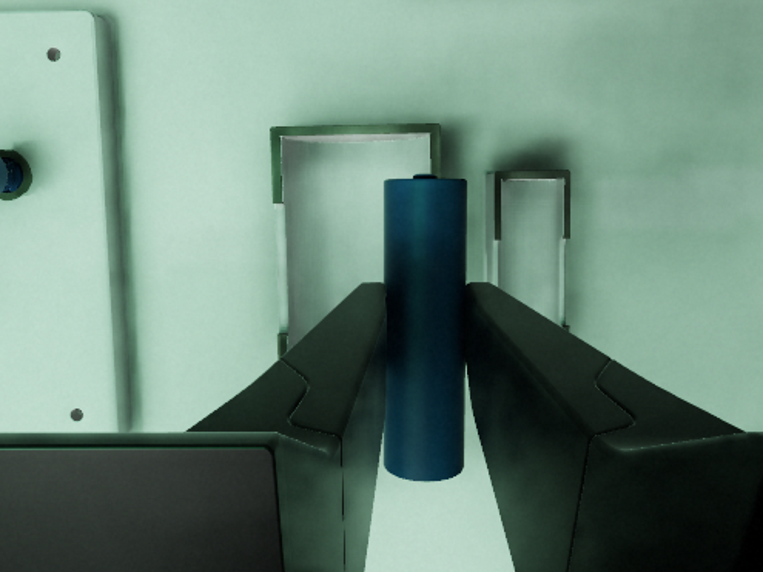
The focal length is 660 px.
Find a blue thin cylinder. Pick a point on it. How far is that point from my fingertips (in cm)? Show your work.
Where the fingertips would meet: at (418, 311), depth ≈ 11.3 cm
Blue thin cylinder: at (413, 440), depth ≈ 10.7 cm
Ahead = object depth - fingertip depth = 10.7 - 11.3 = -0.6 cm
Right of the fingertips ≈ -0.1 cm
Down from the fingertips ≈ 2.0 cm
Straight-line distance = √(ahead² + right² + down²) = √((-0.6)² + (-0.1)² + 2.0²) = 2.1 cm
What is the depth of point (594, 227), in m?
0.173
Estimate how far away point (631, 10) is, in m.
0.168
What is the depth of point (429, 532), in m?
0.181
